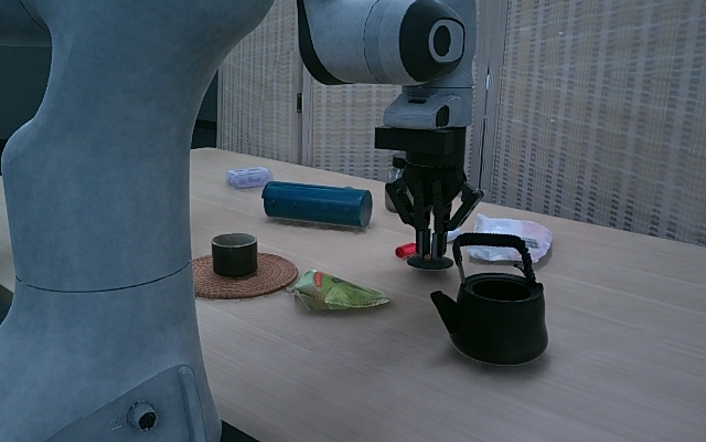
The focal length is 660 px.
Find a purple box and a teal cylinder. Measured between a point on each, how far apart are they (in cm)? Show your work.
Purple box: at (257, 178), depth ≈ 134.2 cm
Teal cylinder: at (321, 201), depth ≈ 106.0 cm
Gap in the image plane ≈ 15.3 cm
Depth gap = 134.2 - 106.0 = 28.2 cm
Straight-line distance = √(gap in the image plane² + depth gap²) = √(15.3² + 28.2²) = 32.1 cm
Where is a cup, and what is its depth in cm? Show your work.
Position in the image: (225, 250)
Edge pixels: (211, 255), (257, 255)
Span in pixels = 257 - 211 = 46 px
True span ≈ 5.7 cm
Distance = focal length · true span / span in pixels = 660 · 5.7 / 46 = 81.8 cm
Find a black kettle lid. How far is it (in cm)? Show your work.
Position in the image: (446, 263)
Edge pixels: (407, 261), (453, 261)
Span in pixels = 453 - 407 = 46 px
True span ≈ 6.0 cm
Distance = focal length · true span / span in pixels = 660 · 6.0 / 46 = 86.1 cm
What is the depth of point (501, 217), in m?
1.150
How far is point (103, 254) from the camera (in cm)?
38.6
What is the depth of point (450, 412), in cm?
55.5
